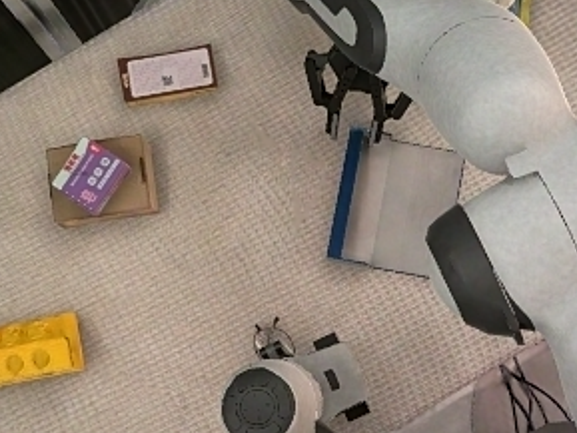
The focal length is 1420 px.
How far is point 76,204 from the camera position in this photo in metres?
1.64

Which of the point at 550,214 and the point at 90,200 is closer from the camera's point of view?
the point at 550,214

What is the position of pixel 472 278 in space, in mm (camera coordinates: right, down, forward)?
(141, 47, 1090)

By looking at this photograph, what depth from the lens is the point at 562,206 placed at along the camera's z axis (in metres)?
1.08

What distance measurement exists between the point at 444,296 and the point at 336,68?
20.33 inches

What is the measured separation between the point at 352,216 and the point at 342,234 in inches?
1.64

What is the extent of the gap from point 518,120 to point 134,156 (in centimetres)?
65.8

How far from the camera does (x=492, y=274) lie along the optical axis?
108.5cm

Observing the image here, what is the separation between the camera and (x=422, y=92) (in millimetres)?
1174

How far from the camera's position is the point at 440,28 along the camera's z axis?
117.5 centimetres

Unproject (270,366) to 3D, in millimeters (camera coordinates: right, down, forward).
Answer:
(-17, 138, 1317)

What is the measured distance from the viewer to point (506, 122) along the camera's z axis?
1092 millimetres

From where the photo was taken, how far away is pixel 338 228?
164.4cm

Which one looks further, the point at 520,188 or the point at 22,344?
the point at 22,344

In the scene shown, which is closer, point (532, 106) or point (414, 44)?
point (532, 106)

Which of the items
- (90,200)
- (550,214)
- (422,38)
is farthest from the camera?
(90,200)

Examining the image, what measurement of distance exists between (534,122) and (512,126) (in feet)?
0.06

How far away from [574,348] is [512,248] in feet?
0.29

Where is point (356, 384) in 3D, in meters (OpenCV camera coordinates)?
(0.068, 0.169, 1.436)

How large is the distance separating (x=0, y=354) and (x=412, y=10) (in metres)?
0.66

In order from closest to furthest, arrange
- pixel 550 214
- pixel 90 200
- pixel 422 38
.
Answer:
pixel 550 214, pixel 422 38, pixel 90 200

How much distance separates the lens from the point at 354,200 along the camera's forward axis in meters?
1.68

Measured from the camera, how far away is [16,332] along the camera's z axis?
1614 millimetres
